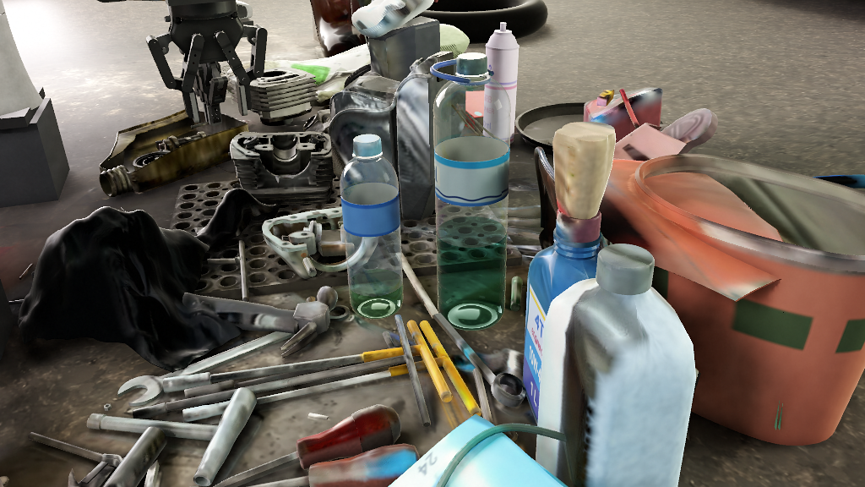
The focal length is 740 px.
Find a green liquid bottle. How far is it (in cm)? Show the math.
Pixel: (481, 108)
Opposite edges: (435, 195), (508, 193)
Span in pixels = sqrt((508 - 435)^2 + (195 - 193)^2) = 73 px
Physical span: about 7.6 cm
Depth = focal length * physical span / span in pixels = 740 * 7.6 / 73 = 77.0 cm
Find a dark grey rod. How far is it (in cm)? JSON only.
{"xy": [421, 402], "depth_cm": 70.4}
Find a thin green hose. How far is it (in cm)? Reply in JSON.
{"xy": [440, 484], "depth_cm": 52.9}
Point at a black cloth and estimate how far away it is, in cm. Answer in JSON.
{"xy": [121, 255], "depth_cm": 80.8}
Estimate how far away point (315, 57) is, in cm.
198.3
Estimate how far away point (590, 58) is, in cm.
190.3
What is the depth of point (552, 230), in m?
0.847
